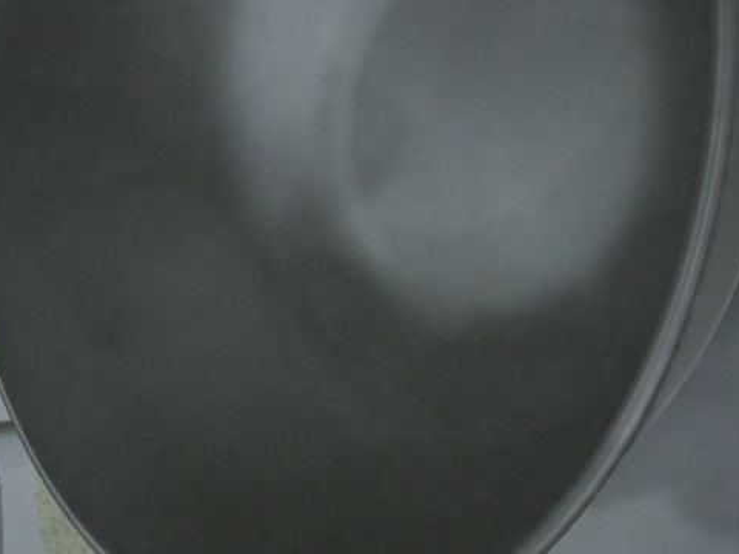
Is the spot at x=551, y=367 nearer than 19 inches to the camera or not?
yes

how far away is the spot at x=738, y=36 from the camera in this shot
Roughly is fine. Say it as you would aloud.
five inches

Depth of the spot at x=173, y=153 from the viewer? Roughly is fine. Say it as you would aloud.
twelve inches

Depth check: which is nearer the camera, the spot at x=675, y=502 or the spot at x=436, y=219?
the spot at x=675, y=502

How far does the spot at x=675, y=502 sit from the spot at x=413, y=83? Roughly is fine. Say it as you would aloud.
five inches

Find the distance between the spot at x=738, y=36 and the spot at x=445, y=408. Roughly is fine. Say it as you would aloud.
six inches

